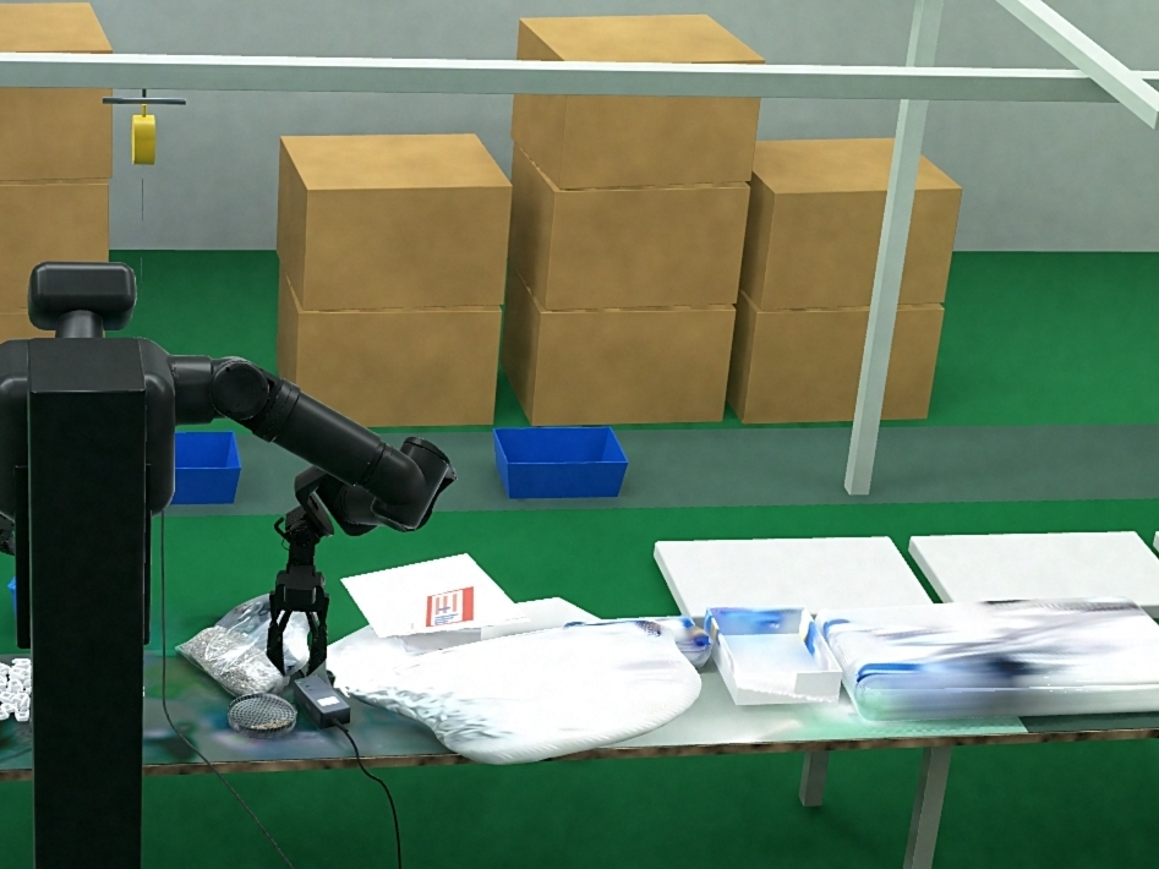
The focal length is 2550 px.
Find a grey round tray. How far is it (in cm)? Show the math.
Location: (274, 711)
Opposite edges: (227, 716), (296, 716)
Size in pixels = 296 − 227 = 69 px
Real size ≈ 11.0 cm
Depth = focal length × real size ÷ size in pixels = 2550 × 11.0 ÷ 69 = 406.5 cm
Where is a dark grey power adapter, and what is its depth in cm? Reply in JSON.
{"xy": [311, 692], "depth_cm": 418.8}
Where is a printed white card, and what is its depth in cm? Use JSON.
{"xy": [411, 608], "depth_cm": 432.8}
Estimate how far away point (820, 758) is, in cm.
534.9
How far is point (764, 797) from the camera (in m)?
5.421
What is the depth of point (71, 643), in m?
3.449
